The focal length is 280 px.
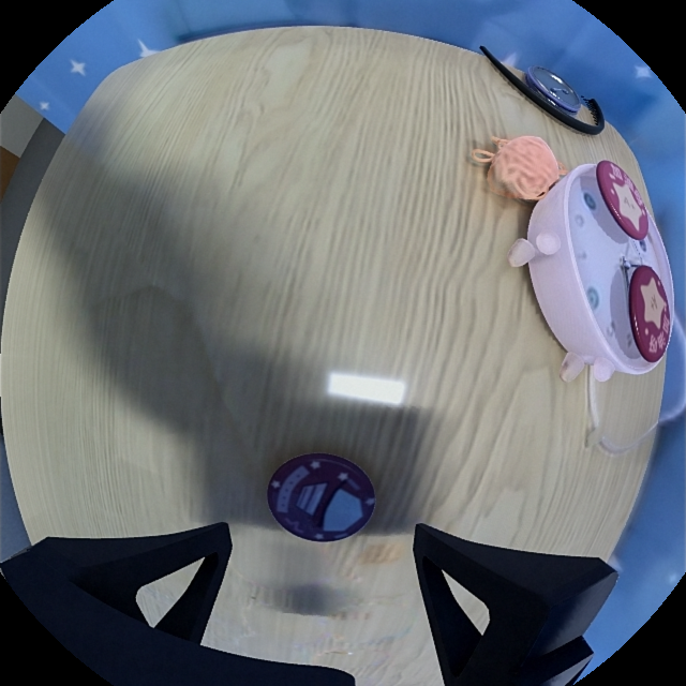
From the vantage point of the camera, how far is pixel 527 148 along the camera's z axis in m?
0.102

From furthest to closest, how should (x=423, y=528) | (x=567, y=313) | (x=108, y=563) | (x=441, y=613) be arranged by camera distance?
1. (x=567, y=313)
2. (x=423, y=528)
3. (x=441, y=613)
4. (x=108, y=563)

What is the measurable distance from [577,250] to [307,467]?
0.546 ft

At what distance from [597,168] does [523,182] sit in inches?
1.88

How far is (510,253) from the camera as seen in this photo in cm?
12.2

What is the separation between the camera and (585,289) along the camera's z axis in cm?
9.9

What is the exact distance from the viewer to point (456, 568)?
0.053 metres

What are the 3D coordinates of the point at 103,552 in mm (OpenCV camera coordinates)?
(-54, 48, 35)

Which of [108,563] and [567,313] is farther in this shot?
[567,313]

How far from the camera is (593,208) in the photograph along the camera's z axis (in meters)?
0.101

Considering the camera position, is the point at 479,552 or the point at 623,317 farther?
the point at 623,317

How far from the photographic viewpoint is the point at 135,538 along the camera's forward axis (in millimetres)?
50

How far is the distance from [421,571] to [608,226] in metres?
0.193

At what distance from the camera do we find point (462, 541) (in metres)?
0.062

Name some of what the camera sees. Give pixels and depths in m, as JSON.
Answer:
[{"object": "magenta star brooch", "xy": [627, 198], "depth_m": 0.084}, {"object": "peach hair tie", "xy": [531, 154], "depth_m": 0.101}, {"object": "black plastic headband", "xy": [533, 95], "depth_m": 0.127}]

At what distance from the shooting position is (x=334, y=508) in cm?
11.9

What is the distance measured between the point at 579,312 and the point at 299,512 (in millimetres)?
160

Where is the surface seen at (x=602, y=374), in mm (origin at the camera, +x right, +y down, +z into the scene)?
(124, 15, 95)
